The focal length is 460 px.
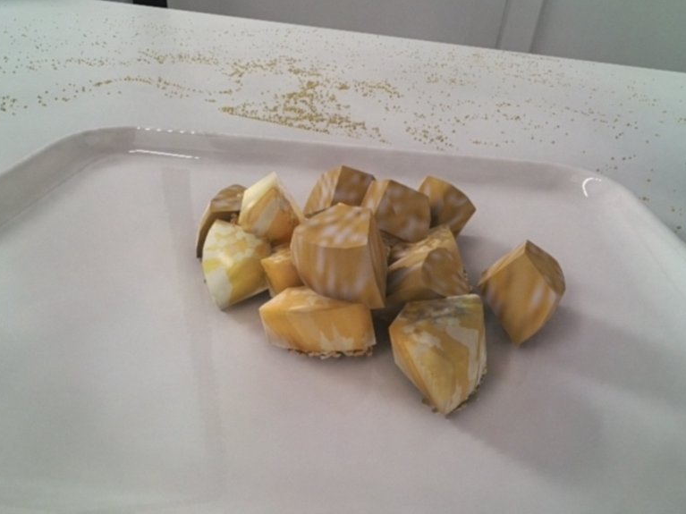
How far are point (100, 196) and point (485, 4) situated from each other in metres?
0.937

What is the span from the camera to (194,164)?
218mm

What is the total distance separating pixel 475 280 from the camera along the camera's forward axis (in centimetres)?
15.7

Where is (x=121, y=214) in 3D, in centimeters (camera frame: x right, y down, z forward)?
(-8.7, -1.7, 17.5)

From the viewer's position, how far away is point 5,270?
0.142m

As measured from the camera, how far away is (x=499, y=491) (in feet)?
0.315

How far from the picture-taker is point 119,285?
0.140 m

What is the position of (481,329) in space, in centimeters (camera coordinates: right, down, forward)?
(3.4, 1.8, 11.4)

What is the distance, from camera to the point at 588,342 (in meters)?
0.136

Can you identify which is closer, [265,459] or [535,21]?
[265,459]

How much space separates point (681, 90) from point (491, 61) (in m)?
0.174

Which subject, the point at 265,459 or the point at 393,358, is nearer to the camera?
the point at 265,459

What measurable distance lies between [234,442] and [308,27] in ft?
2.063

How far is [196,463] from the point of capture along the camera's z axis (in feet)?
0.311

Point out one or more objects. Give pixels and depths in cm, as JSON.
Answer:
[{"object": "food chunk", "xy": [233, 250], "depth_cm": 14.0}]

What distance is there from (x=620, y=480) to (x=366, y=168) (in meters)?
0.159

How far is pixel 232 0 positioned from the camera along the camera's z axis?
107.1 cm

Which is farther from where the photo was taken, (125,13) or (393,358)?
(125,13)
